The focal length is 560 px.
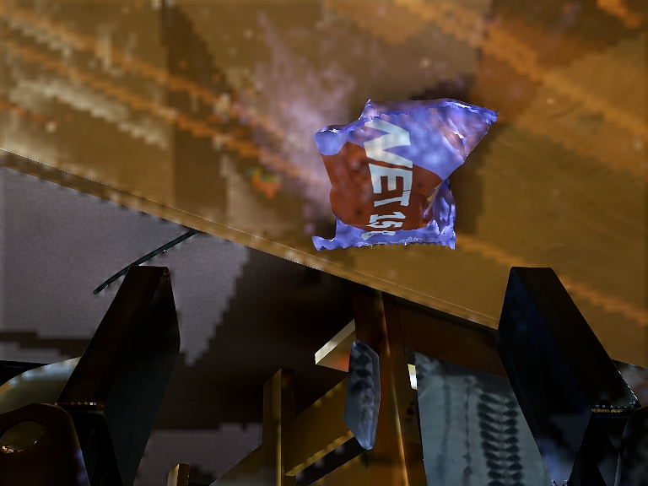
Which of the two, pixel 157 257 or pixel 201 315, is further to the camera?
pixel 201 315

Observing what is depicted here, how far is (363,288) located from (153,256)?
1.723ft

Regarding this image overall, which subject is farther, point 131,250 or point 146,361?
point 131,250

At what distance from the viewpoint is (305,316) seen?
5.031 feet

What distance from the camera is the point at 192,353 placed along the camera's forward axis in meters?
1.649

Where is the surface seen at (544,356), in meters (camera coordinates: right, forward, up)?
(0.036, 0.093, -0.019)

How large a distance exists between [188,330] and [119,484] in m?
1.525

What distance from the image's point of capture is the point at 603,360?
8.5cm

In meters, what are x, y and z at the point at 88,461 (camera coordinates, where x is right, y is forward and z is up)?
(-0.032, 0.076, -0.030)

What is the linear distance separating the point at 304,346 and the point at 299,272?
35.4 centimetres

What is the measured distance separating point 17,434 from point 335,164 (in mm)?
97

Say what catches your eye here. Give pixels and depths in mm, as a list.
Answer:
- purple snack wrapper (387, 190): 150 mm

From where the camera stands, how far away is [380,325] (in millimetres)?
1327

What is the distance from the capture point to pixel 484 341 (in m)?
1.453

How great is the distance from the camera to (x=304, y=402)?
193.4cm

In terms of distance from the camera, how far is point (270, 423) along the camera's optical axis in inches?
65.85

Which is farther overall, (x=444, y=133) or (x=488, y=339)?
(x=488, y=339)

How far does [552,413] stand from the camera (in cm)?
9.0
